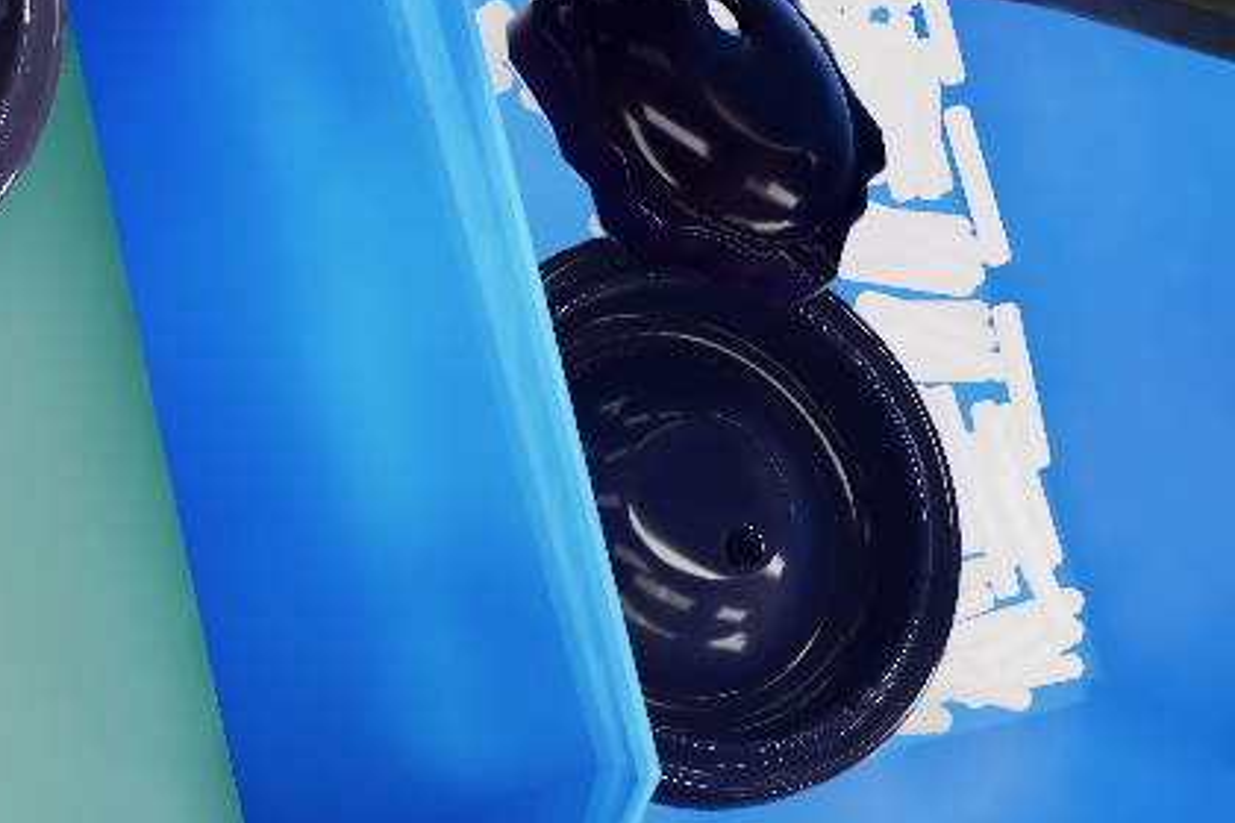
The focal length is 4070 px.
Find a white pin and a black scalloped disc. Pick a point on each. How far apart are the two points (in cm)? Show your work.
White pin: pixel (1018, 386), depth ≈ 46.4 cm
Black scalloped disc: pixel (736, 113), depth ≈ 42.9 cm
Offset across the image ≈ 4.7 cm
Depth offset = 46.4 − 42.9 = 3.5 cm
Distance = √(offset across the image² + depth offset²) = √(4.7² + 3.5²) = 5.9 cm
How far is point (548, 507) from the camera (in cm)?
35.8
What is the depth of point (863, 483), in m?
0.444
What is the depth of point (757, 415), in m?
0.436
